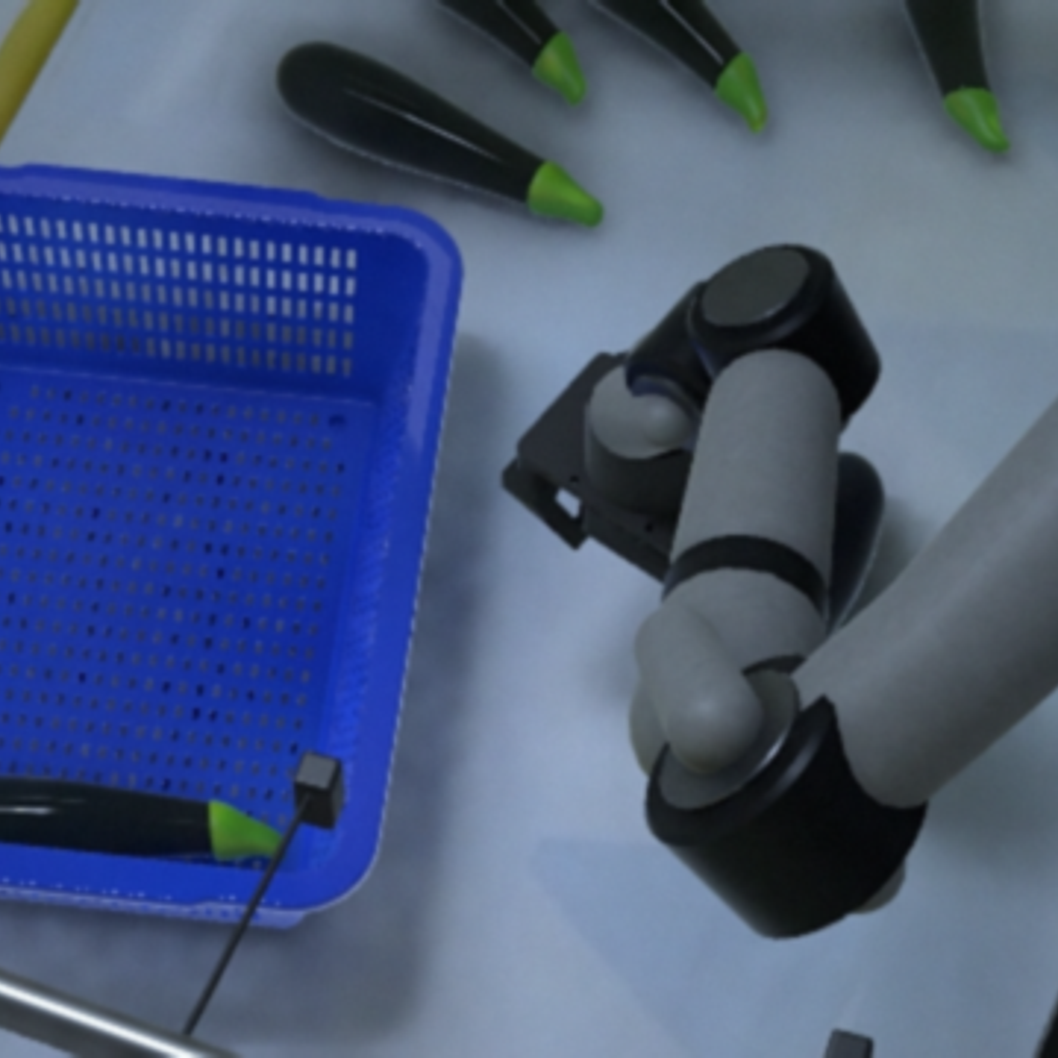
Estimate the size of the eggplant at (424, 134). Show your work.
True size: about 17.4 cm
Opposite edges: (279, 62), (602, 223)
Size in the image = sqrt((602 - 279)^2 + (223 - 62)^2) = 361 px
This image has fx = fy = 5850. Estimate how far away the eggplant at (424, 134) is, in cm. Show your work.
Distance = focal length * true size / size in the image = 5850 * 17.4 / 361 = 282.0 cm
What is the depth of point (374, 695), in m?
2.536
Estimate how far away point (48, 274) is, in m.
2.708
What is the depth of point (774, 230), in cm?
279.2
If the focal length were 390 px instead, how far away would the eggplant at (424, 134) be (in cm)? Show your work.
Distance = focal length * true size / size in the image = 390 * 17.4 / 361 = 18.8 cm
